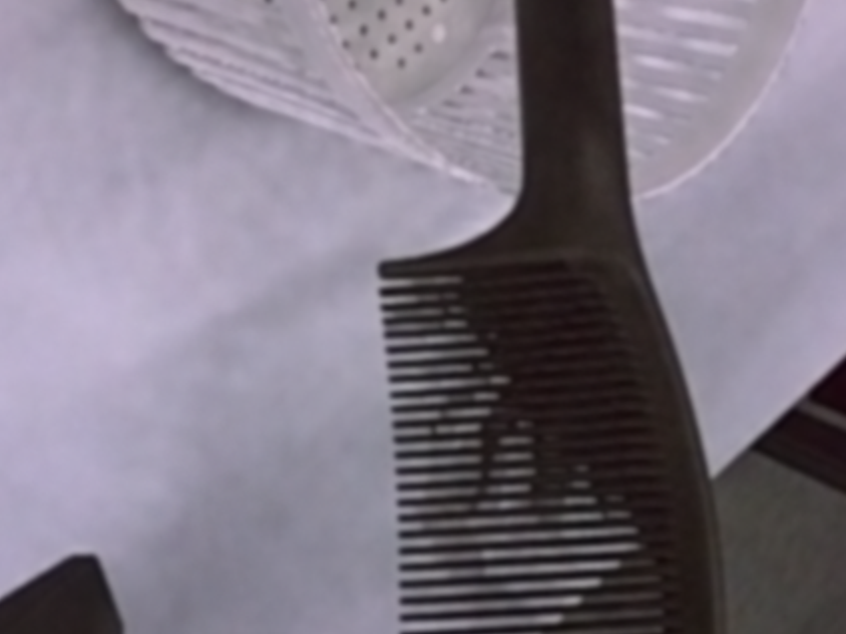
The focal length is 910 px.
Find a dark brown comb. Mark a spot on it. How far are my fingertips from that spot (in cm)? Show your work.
Where the fingertips would meet: pixel (490, 579), depth ≈ 11.2 cm
Dark brown comb: pixel (598, 299), depth ≈ 15.1 cm
Ahead = object depth − fingertip depth = 15.1 − 11.2 = 3.9 cm
Right of the fingertips ≈ 1.8 cm
Down from the fingertips ≈ -4.0 cm
Straight-line distance = √(ahead² + right² + down²) = √(3.9² + 1.8² + (-4.0)²) = 5.9 cm
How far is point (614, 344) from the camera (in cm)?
15.0
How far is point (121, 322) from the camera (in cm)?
22.4
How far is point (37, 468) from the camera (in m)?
0.224
